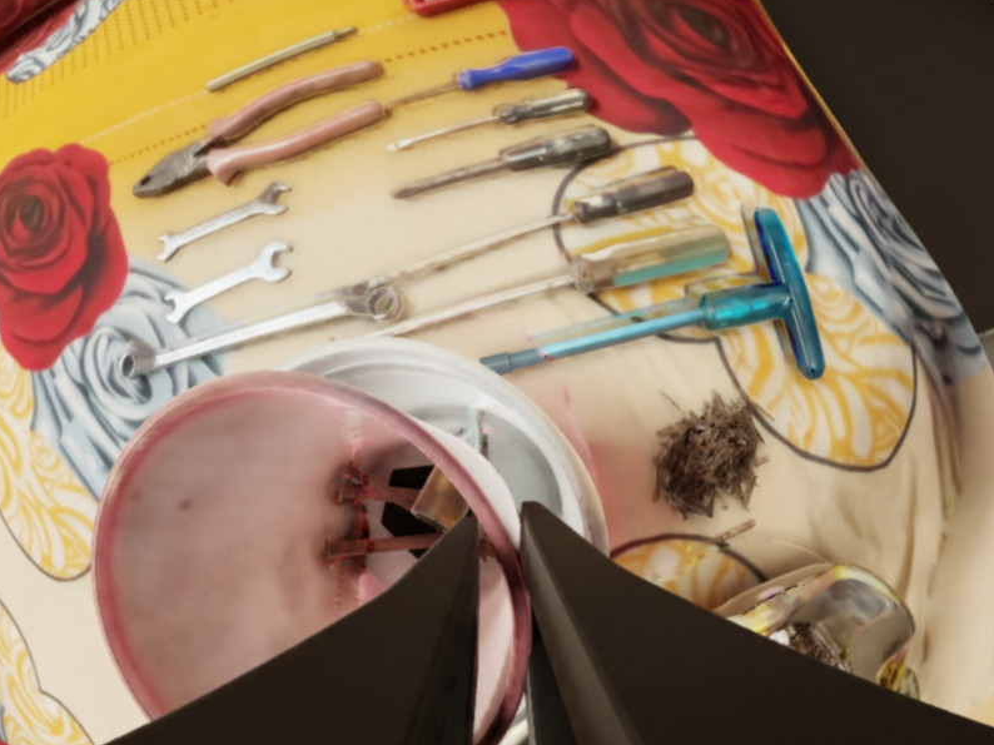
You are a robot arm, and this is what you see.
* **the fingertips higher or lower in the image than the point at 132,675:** higher
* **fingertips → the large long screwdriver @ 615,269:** 21.0 centimetres
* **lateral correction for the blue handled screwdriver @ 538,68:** right by 2.8 centimetres
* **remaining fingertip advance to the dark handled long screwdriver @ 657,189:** 22.2 centimetres
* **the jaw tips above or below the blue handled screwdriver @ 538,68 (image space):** below
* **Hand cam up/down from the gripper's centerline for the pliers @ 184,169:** up
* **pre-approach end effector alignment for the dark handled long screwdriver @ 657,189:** right by 9.4 centimetres and up by 6.6 centimetres
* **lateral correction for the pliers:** left
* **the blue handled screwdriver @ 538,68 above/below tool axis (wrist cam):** up by 14.7 centimetres
